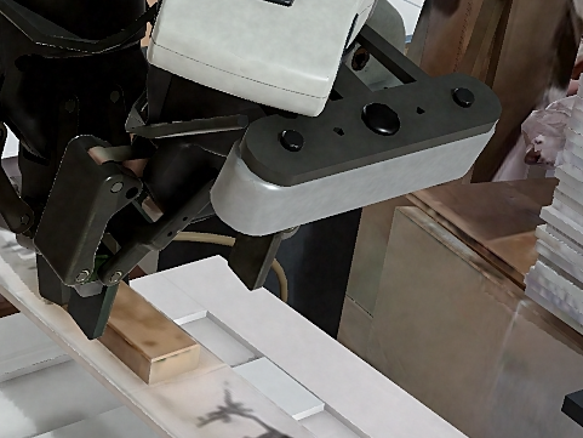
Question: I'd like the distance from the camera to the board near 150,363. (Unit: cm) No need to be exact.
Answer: In this image, the depth of the board near 150,363 is roughly 66 cm.

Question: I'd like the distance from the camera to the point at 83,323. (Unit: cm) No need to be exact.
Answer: In this image, the depth of the point at 83,323 is roughly 64 cm.

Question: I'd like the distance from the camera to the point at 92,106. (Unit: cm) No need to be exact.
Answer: In this image, the depth of the point at 92,106 is roughly 69 cm.

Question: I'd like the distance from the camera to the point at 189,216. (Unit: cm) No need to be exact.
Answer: In this image, the depth of the point at 189,216 is roughly 60 cm.

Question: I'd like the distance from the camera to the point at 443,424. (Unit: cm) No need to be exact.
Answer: In this image, the depth of the point at 443,424 is roughly 83 cm.

